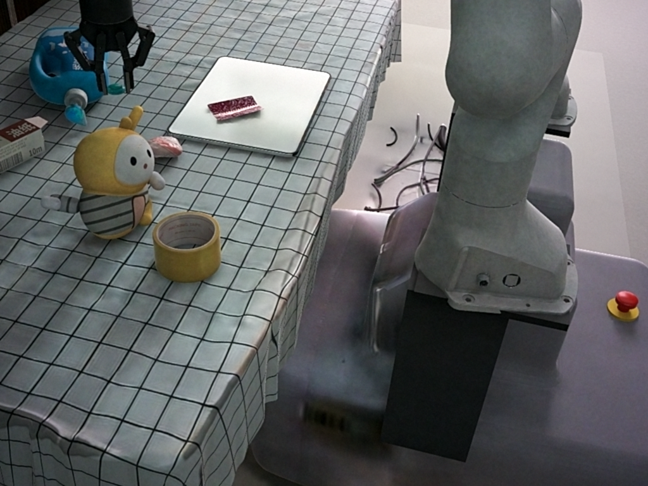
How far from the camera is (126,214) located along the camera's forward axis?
1.044 m

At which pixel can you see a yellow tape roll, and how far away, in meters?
(165, 256), 1.008 meters

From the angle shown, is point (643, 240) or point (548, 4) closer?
point (548, 4)

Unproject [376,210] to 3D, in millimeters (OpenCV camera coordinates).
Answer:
(148, -92, 2217)

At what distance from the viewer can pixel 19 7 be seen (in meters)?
2.208

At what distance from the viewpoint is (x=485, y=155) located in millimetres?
920

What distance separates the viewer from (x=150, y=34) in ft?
3.836

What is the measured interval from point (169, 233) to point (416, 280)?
1.125 feet

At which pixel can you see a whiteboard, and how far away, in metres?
[257, 133], 1.319 metres

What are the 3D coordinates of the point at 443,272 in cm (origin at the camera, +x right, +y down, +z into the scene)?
(15.7, 3.9, 102.9)

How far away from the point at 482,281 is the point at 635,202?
157.0 centimetres

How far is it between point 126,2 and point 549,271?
0.694 m

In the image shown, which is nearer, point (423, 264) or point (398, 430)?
point (423, 264)

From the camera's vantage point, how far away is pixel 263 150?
128.0cm

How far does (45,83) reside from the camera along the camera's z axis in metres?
1.320

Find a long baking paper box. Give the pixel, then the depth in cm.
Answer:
[25, 139], 120.4 cm

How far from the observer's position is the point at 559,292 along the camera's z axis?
1028 mm

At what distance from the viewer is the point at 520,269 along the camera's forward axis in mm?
1002

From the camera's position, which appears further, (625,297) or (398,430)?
(625,297)

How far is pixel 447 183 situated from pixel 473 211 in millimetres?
49

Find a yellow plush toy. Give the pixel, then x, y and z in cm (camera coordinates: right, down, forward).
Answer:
[114, 156], at (-27.1, -11.2, 100.9)
